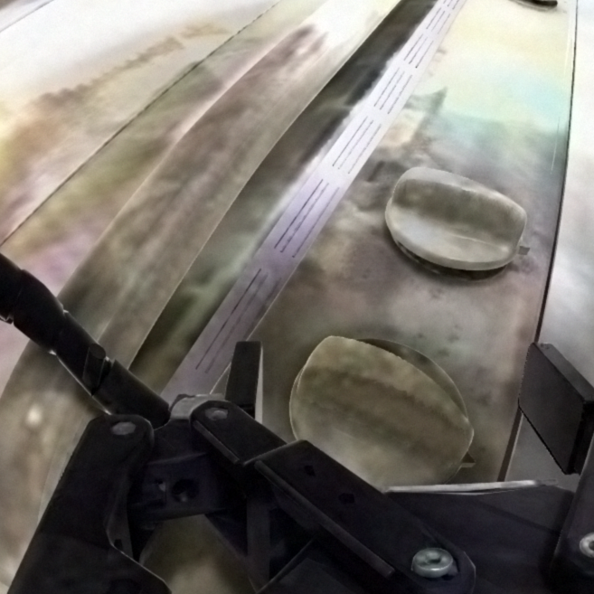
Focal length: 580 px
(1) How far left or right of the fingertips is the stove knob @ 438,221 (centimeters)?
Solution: right: 2.6 centimeters
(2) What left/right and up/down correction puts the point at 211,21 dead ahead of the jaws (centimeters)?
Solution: left: 9.2 centimeters, then up: 14.8 centimeters
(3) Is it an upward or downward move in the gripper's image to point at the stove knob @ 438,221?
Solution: up
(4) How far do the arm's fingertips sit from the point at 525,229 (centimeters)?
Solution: about 10.6 centimeters
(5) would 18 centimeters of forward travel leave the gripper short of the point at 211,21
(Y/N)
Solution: Y
